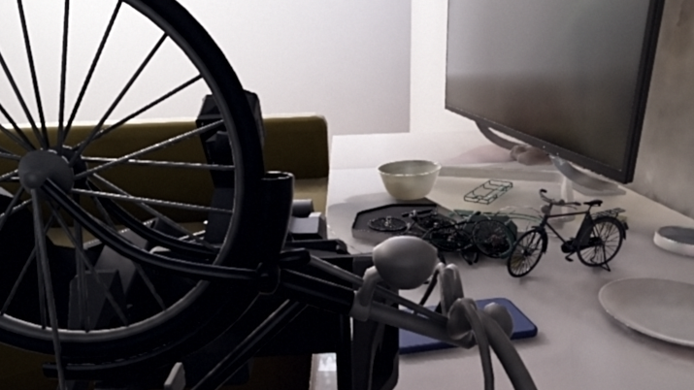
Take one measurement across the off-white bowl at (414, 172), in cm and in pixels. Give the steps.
True size ≈ 10.6 cm
Opposite edges: (381, 179), (436, 179)
Size in pixels = 436 - 381 = 55 px
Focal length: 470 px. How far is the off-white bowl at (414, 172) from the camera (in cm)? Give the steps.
Distance from the camera = focal length · true size / size in pixels = 470 · 10.6 / 55 = 90.6 cm
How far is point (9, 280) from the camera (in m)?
0.433
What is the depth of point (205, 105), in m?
0.211
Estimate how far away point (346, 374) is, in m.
0.089
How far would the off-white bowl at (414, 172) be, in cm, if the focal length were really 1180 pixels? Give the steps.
Distance from the camera = focal length · true size / size in pixels = 1180 · 10.6 / 55 = 227.4 cm
